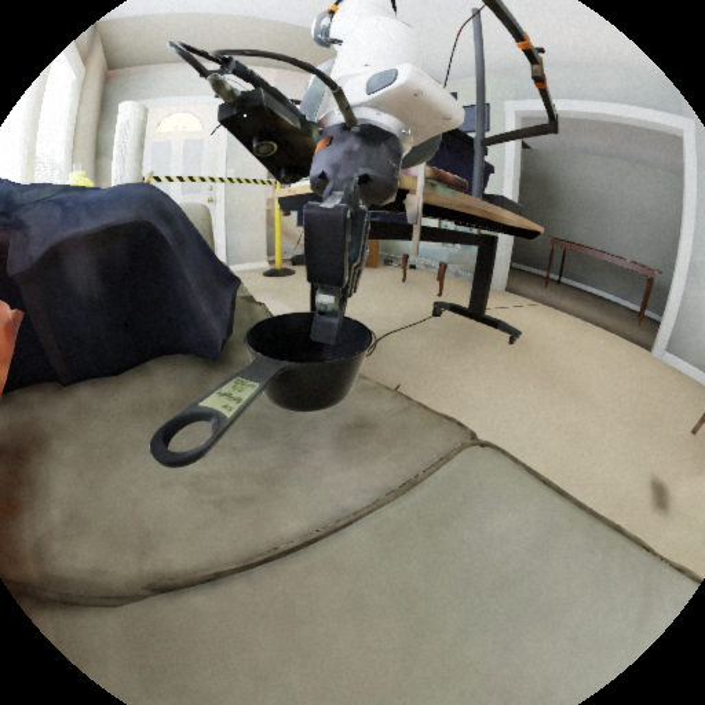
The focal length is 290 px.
I'm trying to figure out if the spot at pixel 492,522 or the spot at pixel 416,384 is closer to the camera. Which? Reply in plain English.
=> Between the spot at pixel 492,522 and the spot at pixel 416,384, the one more in the foreground is the spot at pixel 492,522.
how far is the spot at pixel 291,354 from the tower fan near 134,145 in real life
(in metres) Reply in plain English.
=> A string stretched from the tower fan near 134,145 to the spot at pixel 291,354 would measure 1.524 metres.
Tell me the distance between the spot at pixel 573,424 and the spot at pixel 416,384. (in metres) Reply in plain English.
=> The estimated distance from the spot at pixel 416,384 to the spot at pixel 573,424 is 0.667 metres.
Report the depth value at the tower fan near 134,145. (in metres) Reply in plain English.
=> The image puts the tower fan near 134,145 at a depth of 0.834 metres.
Which is closest to the camera between the spot at pixel 424,445 and the spot at pixel 573,424? Reply in plain English.
=> Comparing how far the spot at pixel 424,445 and the spot at pixel 573,424 are from the camera, the nearer is the spot at pixel 424,445.
What's the distance to the spot at pixel 291,354 from the camera position in metres? Reply in plain English.
=> The camera sees the spot at pixel 291,354 at a depth of 0.226 metres.
Report the depth value at the spot at pixel 445,651. (in metres) Reply in plain English.
=> Measured from the camera, the spot at pixel 445,651 is 0.064 metres away.
